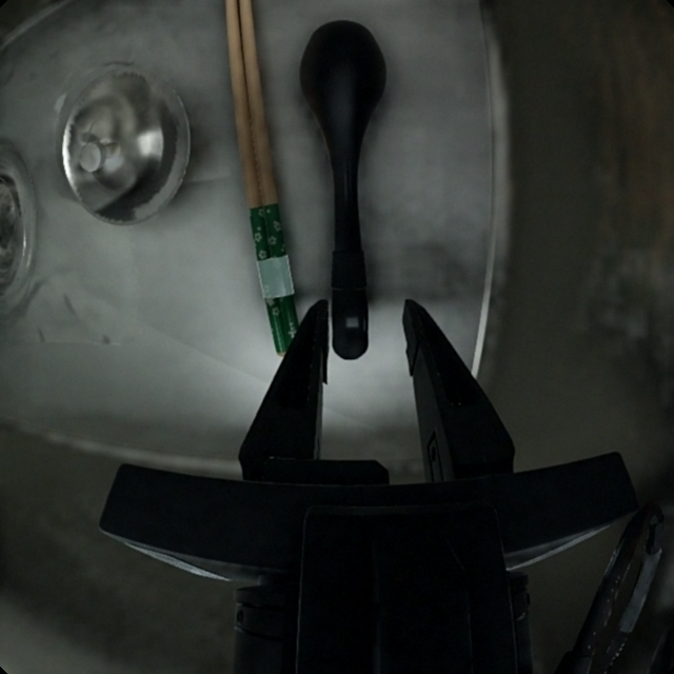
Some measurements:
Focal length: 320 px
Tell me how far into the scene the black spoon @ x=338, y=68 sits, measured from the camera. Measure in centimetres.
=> Depth: 9.8 centimetres.
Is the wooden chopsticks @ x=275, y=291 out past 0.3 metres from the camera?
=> No.
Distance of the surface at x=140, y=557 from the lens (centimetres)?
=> Around 12.2 centimetres.
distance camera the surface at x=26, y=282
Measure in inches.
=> 6.3 inches.
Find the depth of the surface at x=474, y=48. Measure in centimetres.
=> It's about 10.7 centimetres away.
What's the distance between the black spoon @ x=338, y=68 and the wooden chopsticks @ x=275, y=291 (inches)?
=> That's roughly 4.0 inches.
